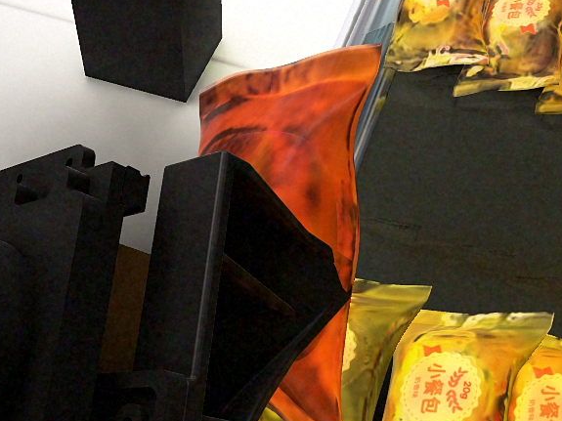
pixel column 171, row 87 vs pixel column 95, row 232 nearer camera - pixel column 95, row 232
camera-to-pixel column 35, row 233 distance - 18.9 cm
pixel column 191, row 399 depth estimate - 17.4 cm
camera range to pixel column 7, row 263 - 18.3 cm
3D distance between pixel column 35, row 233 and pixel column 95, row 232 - 1.6 cm
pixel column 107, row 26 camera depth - 109.3 cm
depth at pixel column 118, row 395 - 18.3 cm
